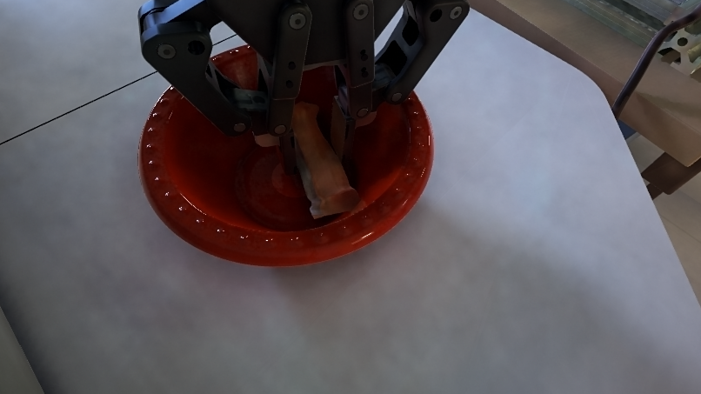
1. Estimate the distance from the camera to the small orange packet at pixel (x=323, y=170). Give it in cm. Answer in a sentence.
In camera coordinates, the small orange packet at pixel (x=323, y=170) has a depth of 22.9 cm.
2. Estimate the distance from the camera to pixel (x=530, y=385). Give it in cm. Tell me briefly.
In camera coordinates, pixel (x=530, y=385) has a depth of 18.6 cm.
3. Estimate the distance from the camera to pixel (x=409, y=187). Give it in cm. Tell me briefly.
In camera coordinates, pixel (x=409, y=187) has a depth of 18.1 cm.
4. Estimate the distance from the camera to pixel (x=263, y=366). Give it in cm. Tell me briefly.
In camera coordinates, pixel (x=263, y=366) has a depth of 18.5 cm.
